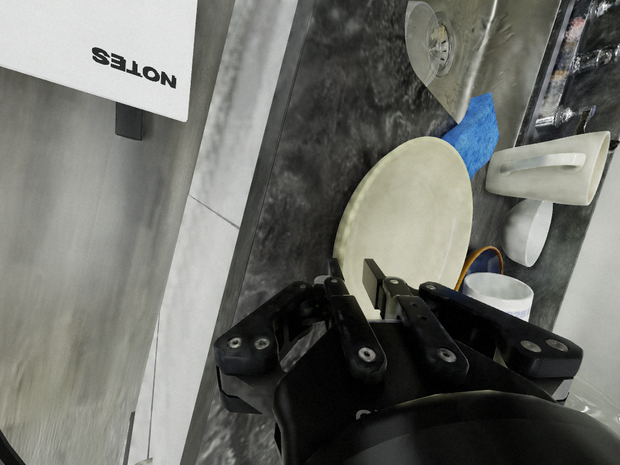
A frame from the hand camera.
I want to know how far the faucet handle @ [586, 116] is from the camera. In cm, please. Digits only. 39.0
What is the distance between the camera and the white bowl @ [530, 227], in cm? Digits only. 37.4
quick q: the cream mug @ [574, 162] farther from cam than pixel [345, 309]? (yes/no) Yes.
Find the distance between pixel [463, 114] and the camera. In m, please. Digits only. 0.510
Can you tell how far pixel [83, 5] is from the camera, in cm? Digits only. 16.8
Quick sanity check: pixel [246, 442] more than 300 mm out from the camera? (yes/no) No.
